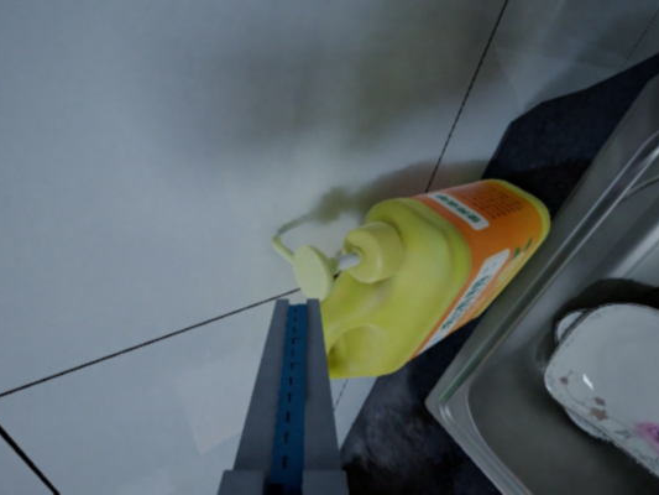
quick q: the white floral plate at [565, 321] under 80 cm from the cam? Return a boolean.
True
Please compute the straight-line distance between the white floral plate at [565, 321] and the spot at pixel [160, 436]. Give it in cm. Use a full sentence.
The vector from the white floral plate at [565, 321] to the spot at pixel [160, 436] has a length of 48.3 cm.
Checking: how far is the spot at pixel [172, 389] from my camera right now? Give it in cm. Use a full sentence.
The spot at pixel [172, 389] is at a depth of 21.9 cm.
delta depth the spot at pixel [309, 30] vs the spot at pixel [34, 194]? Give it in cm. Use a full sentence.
Relative to the camera, the spot at pixel [309, 30] is deeper than the spot at pixel [34, 194] by 2.9 cm.
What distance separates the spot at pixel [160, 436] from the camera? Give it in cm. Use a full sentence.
In camera coordinates, the spot at pixel [160, 436] has a depth of 24.3 cm.
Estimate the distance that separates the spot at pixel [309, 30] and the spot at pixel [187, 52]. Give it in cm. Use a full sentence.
The spot at pixel [309, 30] and the spot at pixel [187, 52] are 5.5 cm apart.
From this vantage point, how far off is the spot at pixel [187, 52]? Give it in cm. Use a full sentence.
The spot at pixel [187, 52] is at a depth of 11.3 cm.
